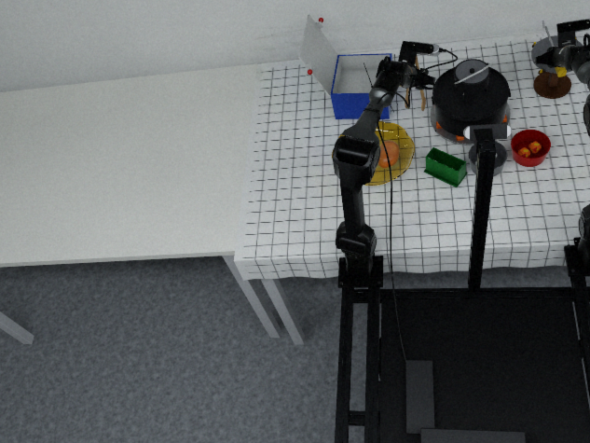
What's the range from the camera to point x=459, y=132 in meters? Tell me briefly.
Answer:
Estimated at 1.87 m.
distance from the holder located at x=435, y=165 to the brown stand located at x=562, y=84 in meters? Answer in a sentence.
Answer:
They're about 0.51 m apart.
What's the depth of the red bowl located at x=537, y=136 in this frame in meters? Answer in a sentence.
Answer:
I'd estimate 1.82 m.
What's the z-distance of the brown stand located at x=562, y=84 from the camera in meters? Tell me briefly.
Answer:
1.93 m.
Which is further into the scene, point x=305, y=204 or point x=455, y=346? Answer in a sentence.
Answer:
Point x=305, y=204 is further.
